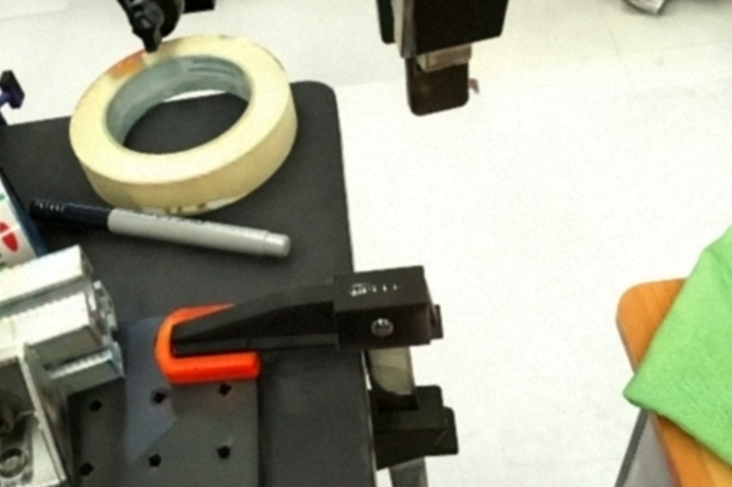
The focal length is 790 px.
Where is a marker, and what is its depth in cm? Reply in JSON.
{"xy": [222, 239], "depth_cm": 35.0}
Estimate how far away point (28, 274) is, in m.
0.297
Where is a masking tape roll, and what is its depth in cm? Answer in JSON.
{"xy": [132, 96], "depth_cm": 42.3}
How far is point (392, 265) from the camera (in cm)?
125.2
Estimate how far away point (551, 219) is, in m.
1.266
